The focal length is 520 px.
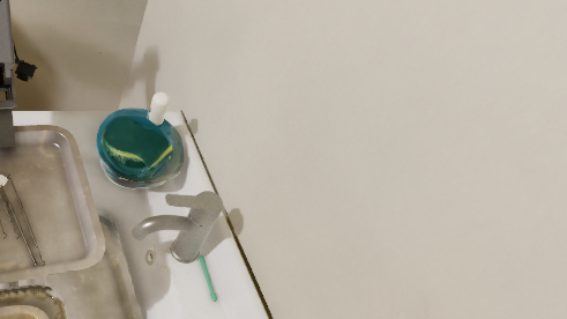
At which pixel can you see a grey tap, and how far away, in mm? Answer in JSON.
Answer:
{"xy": [189, 224], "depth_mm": 879}

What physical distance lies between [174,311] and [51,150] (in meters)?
0.338

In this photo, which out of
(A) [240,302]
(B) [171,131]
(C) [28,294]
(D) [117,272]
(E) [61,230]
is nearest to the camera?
(C) [28,294]

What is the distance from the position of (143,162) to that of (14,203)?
260 millimetres

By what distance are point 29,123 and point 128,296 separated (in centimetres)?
36.8

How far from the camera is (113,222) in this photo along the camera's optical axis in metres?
1.017

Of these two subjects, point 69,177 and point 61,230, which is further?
point 69,177

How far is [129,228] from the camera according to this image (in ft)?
3.306

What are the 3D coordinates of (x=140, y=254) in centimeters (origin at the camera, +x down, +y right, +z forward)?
(18.1, -27.5, 97.2)

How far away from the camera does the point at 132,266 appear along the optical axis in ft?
3.211

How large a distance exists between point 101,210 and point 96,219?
30.0cm

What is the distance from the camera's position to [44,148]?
81.5cm

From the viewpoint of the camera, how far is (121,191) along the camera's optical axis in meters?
1.024

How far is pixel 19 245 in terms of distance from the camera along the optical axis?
2.293 ft

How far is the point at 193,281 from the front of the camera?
36.34 inches

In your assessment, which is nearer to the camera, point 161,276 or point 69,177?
point 69,177

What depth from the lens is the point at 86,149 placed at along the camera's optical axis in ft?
3.338

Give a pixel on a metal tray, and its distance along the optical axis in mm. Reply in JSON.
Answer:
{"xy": [37, 165], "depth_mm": 789}

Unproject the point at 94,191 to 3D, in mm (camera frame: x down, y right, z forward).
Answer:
(64, -382, 1027)
